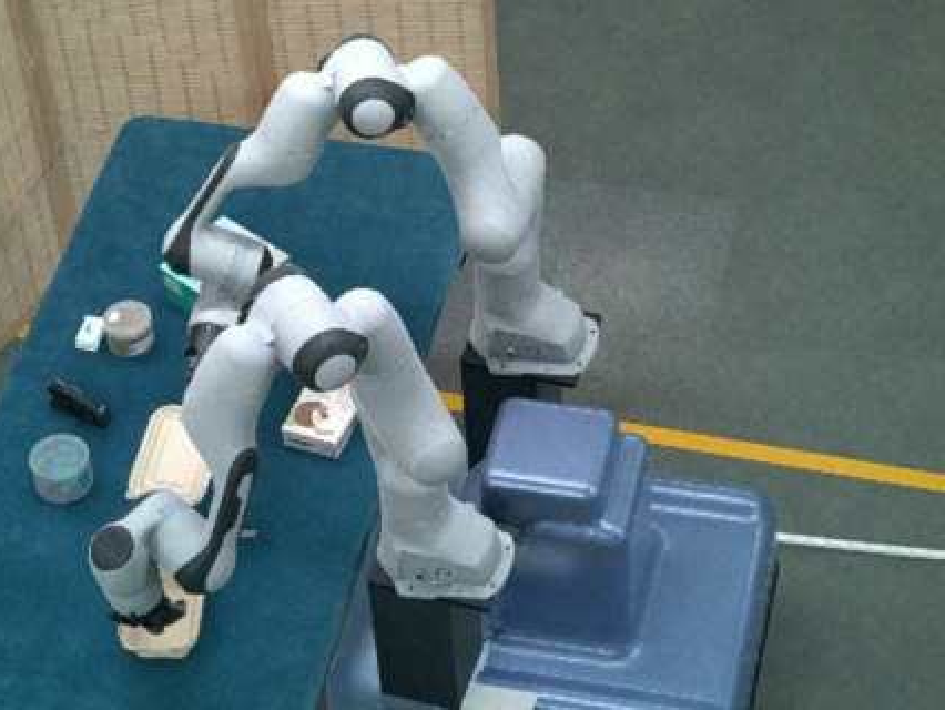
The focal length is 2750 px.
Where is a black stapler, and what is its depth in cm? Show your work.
Location: (92, 409)
Edges: (46, 388), (111, 421)
Apparent size = sqrt((111 - 46)^2 + (421 - 388)^2) = 73 px
Physical size ≈ 12.6 cm
Depth = focal length * physical size / apparent size = 2750 * 12.6 / 73 = 474.7 cm
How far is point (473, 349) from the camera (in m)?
4.796
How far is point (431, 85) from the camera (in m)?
4.384
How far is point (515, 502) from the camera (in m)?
4.586
